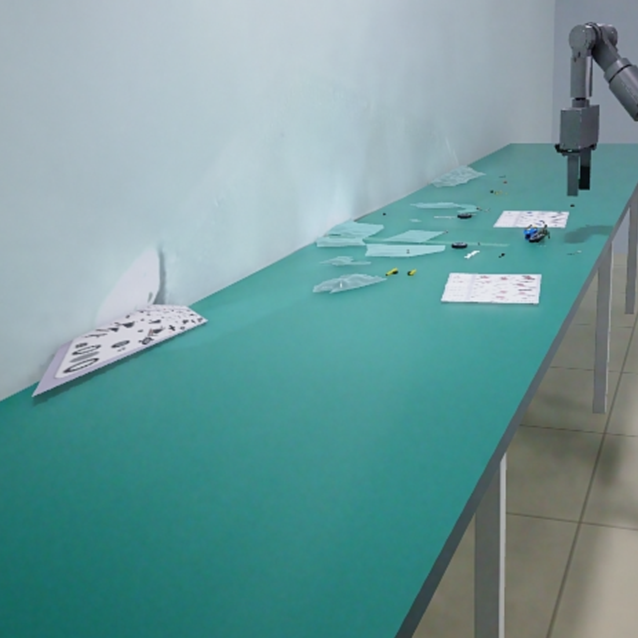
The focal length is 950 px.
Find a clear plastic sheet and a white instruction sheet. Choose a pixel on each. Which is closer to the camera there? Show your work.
Clear plastic sheet: pixel (414, 250), depth ≈ 204.9 cm
White instruction sheet: pixel (546, 217), depth ≈ 239.8 cm
Comparison: 204.9 < 239.8
Closer to the camera: clear plastic sheet
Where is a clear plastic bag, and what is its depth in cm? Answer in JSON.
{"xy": [334, 283], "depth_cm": 174.0}
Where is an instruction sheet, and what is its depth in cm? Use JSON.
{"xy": [159, 320], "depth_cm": 149.4}
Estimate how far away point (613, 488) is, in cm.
257.8
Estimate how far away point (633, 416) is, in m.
3.07
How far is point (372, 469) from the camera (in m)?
0.99
